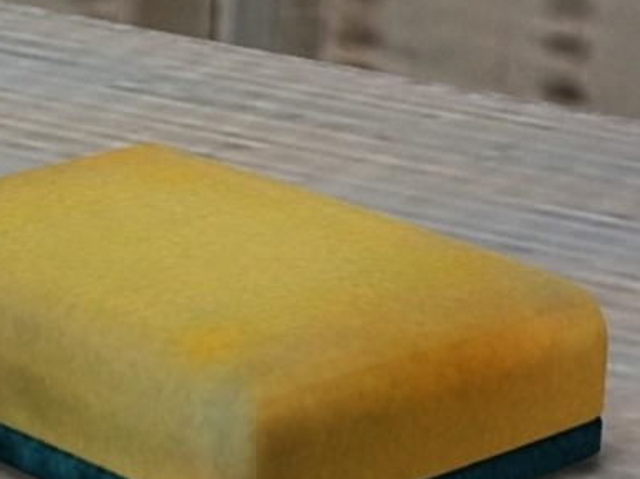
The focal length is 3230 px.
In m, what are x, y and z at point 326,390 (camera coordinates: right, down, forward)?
(0.001, 0.020, 0.421)

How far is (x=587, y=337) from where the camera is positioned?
455mm

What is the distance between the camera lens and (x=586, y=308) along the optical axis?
456 millimetres

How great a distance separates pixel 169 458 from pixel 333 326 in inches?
1.12

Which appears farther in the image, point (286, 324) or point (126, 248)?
point (126, 248)

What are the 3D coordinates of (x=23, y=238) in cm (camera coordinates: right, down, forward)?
(-4.2, 0.0, 46.0)

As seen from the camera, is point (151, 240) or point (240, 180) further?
point (240, 180)

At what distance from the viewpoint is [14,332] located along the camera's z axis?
17.42 inches

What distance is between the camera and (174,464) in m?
0.42

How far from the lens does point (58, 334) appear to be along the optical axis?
0.44 meters

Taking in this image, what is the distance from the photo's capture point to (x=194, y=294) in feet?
1.44

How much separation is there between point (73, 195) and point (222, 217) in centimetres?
2.4

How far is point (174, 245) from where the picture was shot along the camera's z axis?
459 millimetres

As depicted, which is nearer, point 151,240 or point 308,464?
point 308,464

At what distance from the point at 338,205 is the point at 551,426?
0.05 m

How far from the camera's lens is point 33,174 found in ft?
1.61

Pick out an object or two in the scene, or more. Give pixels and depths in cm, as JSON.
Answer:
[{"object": "yellow sponge", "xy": [306, 334], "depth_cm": 42.6}]

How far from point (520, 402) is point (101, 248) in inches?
2.48
